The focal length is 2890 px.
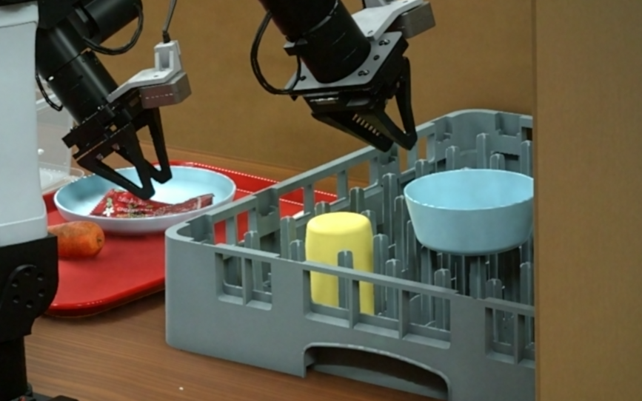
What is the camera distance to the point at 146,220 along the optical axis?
286.2cm

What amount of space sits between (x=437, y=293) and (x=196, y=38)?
0.842m

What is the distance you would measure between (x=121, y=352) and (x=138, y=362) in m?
0.031

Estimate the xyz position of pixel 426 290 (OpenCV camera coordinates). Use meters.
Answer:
(0.087, 0.074, 2.392)

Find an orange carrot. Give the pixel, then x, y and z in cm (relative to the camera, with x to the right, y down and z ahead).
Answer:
(79, 238), at (-23.4, 3.7, 280.2)

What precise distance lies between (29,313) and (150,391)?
8.42 inches

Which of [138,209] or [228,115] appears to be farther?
[228,115]

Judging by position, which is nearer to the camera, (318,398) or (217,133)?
(318,398)

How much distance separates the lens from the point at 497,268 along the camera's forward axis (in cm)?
261.2

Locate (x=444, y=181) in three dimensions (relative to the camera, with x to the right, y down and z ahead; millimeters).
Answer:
(110, -17, 2566)

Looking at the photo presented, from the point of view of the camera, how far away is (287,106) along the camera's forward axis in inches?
121.97

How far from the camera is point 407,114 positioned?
2502mm

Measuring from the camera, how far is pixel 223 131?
3164mm

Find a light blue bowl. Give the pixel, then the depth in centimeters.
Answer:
(492,212), 246.1 centimeters

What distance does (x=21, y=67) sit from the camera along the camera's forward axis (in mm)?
2263

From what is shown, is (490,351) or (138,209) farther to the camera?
(138,209)

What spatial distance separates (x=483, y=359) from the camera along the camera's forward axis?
2.370 metres

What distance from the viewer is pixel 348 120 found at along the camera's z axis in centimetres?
250.2

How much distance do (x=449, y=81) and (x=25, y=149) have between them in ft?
2.529
